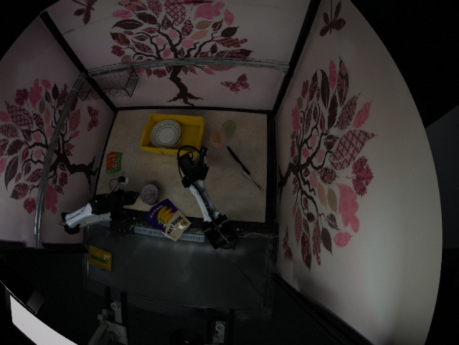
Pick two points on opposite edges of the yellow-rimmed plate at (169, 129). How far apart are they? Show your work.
Physical size ~ 20.6 cm
Opposite edges: (150, 141), (180, 126)
Size in the image = sqrt((180 - 150)**2 + (141 - 126)**2) = 34 px
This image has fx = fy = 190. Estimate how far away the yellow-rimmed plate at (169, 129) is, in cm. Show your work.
Depth = focal length * physical size / size in the image = 190 * 20.6 / 34 = 115.1 cm
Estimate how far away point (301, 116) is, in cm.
76.6
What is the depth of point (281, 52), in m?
0.80
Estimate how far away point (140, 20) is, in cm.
60.2
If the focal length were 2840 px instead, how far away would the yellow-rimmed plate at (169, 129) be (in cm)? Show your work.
Depth = focal length * physical size / size in the image = 2840 * 20.6 / 34 = 1720.7 cm
